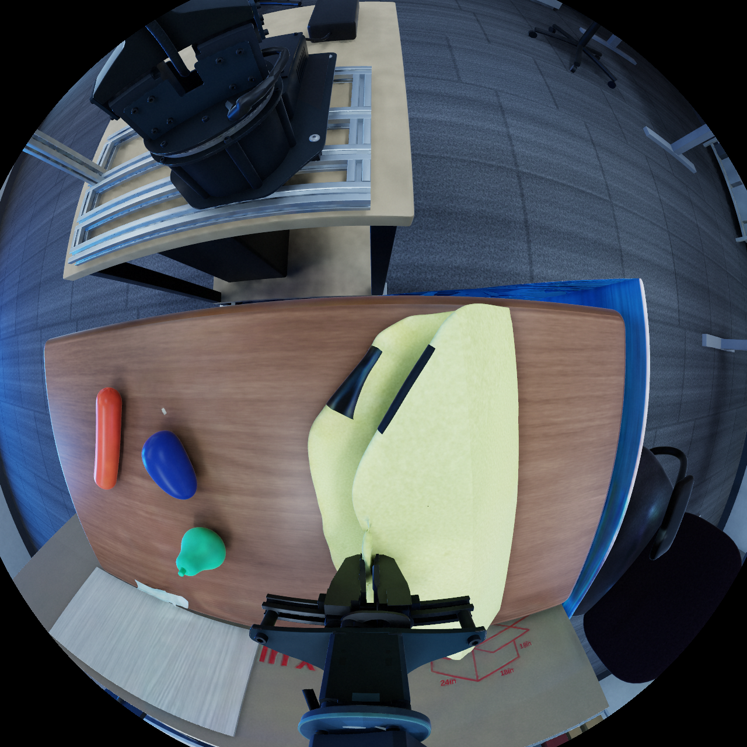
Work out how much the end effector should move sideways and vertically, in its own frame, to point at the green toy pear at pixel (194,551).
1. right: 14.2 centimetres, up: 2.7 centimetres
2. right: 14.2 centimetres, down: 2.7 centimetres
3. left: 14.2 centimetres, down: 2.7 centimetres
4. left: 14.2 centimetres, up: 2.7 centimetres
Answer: 3. left: 14.2 centimetres, down: 2.7 centimetres
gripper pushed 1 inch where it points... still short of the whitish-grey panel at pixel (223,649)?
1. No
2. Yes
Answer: 2. Yes
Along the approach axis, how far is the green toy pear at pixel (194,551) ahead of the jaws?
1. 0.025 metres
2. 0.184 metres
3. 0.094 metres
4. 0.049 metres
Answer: 1. 0.025 metres
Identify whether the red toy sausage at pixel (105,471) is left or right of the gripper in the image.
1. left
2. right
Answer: 1. left
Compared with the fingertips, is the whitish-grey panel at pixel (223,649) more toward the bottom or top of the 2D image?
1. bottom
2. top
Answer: 1. bottom
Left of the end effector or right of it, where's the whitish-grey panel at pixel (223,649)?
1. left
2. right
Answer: 1. left
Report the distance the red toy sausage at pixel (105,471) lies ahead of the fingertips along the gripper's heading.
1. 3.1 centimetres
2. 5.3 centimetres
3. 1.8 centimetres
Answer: 1. 3.1 centimetres
